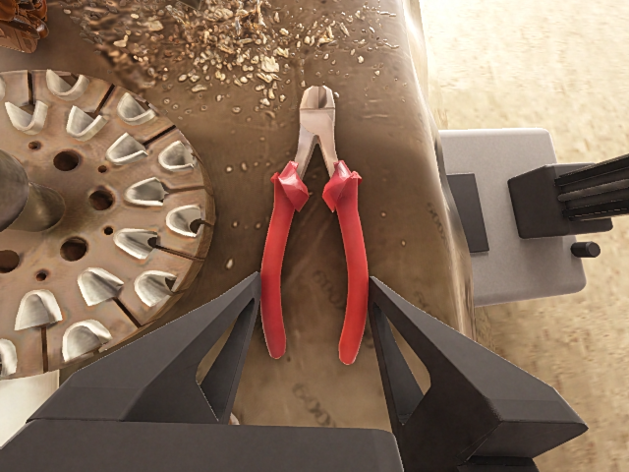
the red-handled cutting pliers at (290,190) depth (from camera): 0.11 metres
camera depth of the point at (613,184): 0.33 metres
real distance the point at (218,307) to the red-handled cutting pliers at (290,190): 0.07 metres
